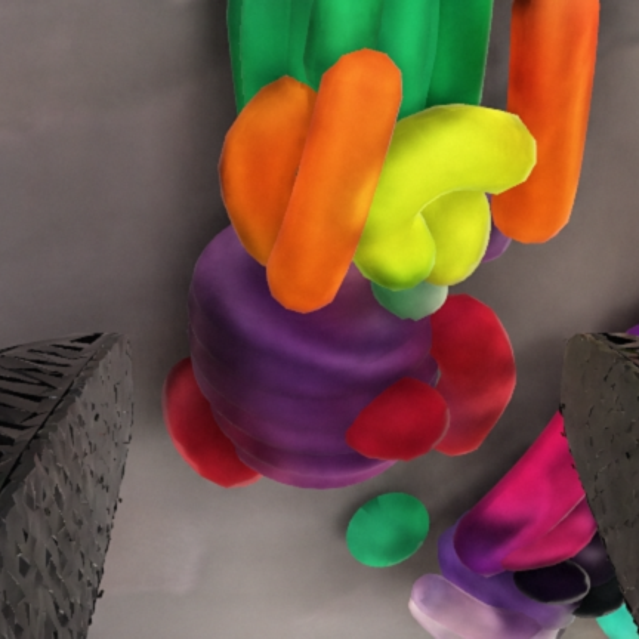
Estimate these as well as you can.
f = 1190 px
Q1. What's the lateral misalignment of the spot at (596, 539) relative to the jaws? Give it in m. Use signs: + is right.
A1. 0.039

Q2. How far should you strafe to line up with the spot at (632, 59)? Give it in m. Count right as positive.
A2. 0.036

Q3. Sideways distance, fingertips to the spot at (296, 589)? Give it in m. Use signs: + is right.
A3. -0.004

